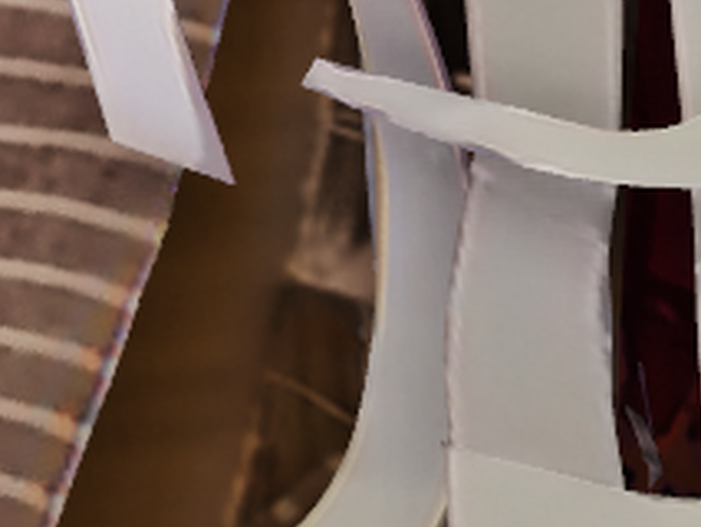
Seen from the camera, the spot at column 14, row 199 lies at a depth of 69.3 centimeters.
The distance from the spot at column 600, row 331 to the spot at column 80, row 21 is 7.6 centimeters.
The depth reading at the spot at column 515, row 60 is 68.2 centimeters.
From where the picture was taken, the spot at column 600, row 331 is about 67.2 centimeters away.
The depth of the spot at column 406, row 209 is 68.6 centimeters.
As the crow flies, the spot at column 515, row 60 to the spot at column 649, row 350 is 4.3 centimeters.
